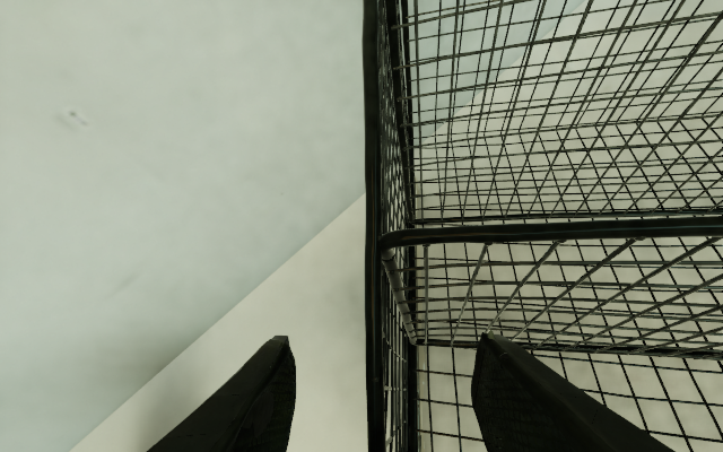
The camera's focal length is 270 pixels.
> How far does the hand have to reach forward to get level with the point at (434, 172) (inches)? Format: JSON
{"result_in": 8}
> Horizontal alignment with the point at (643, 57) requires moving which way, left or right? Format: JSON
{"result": "right"}
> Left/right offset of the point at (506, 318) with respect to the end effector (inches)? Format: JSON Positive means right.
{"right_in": 4}
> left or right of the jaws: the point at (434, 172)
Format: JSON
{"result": "right"}
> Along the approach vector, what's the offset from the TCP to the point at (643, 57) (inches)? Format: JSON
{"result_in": 10}
